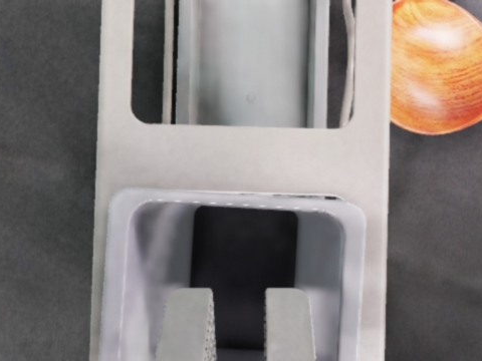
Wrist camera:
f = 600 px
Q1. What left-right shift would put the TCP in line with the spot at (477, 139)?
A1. right: 0.106 meters

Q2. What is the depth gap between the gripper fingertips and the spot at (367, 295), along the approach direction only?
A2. roughly 0.008 meters

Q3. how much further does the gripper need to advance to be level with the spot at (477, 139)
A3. roughly 0.167 meters

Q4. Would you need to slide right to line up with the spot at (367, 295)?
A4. yes

